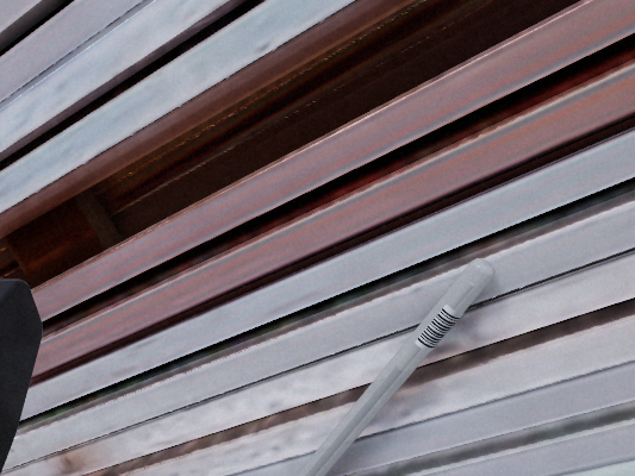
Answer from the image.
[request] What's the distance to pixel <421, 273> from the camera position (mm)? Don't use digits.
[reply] two hundred twenty-nine millimetres
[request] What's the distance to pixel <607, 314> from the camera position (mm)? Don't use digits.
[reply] two hundred ten millimetres
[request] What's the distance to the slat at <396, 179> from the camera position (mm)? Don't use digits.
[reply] two hundred seven millimetres
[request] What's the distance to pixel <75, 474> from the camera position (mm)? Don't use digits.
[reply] two hundred ninety-six millimetres
